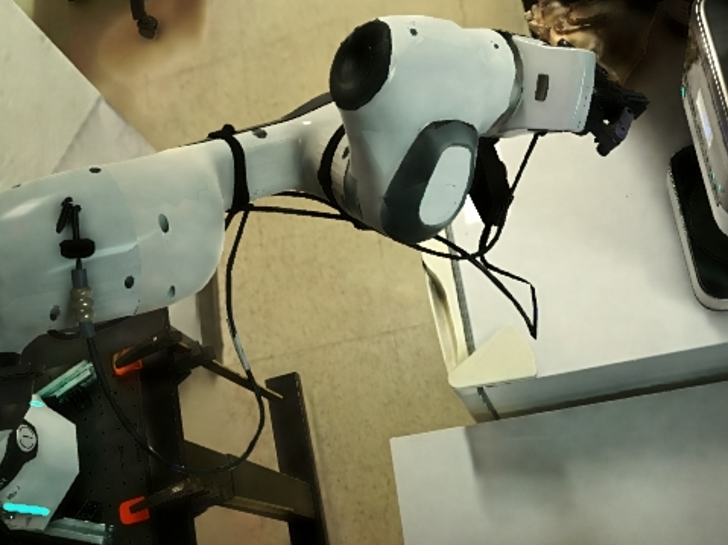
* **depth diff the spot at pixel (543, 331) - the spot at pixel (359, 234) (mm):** -1054
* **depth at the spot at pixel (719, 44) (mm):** 809
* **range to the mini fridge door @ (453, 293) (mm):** 1179
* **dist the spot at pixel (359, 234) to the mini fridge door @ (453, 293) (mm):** 1020
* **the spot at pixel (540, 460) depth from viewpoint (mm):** 1203
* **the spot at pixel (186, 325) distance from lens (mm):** 2100
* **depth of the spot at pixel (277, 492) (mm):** 1678
